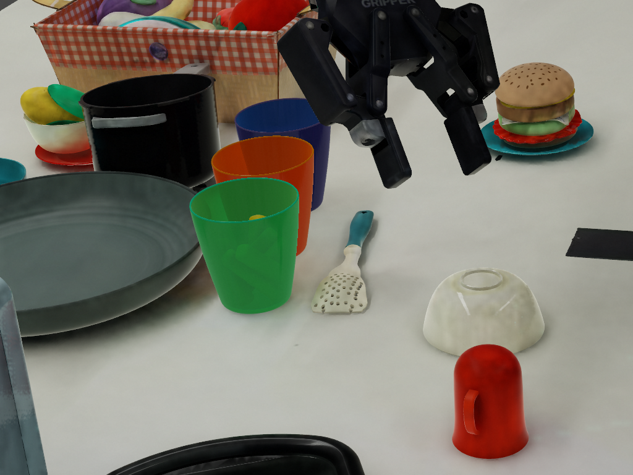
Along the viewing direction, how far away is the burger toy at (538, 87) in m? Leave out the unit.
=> 1.256
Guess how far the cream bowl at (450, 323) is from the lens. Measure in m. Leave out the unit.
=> 0.982
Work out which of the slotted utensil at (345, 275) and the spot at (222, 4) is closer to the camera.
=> slotted utensil at (345, 275)
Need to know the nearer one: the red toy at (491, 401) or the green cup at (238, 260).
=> red toy
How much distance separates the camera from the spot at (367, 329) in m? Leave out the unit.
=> 1.028
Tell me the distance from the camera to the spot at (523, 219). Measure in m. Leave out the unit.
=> 1.167
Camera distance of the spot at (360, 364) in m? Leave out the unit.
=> 0.985
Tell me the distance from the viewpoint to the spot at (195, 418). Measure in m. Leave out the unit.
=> 0.943
